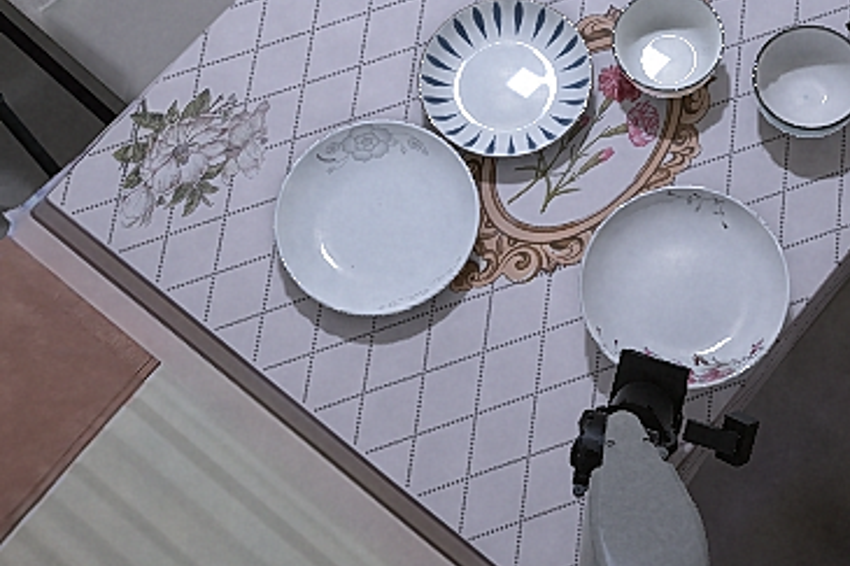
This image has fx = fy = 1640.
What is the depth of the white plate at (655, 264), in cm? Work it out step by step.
True size: about 20.8 cm
Opposite edges: (584, 251), (786, 316)
Size in pixels = sqrt((786 - 584)^2 + (316 - 251)^2) = 212 px
Depth = focal length * true size / size in pixels = 1640 * 20.8 / 212 = 160.9 cm
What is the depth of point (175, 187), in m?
1.72
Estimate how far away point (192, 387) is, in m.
1.65
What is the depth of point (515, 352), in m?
1.65
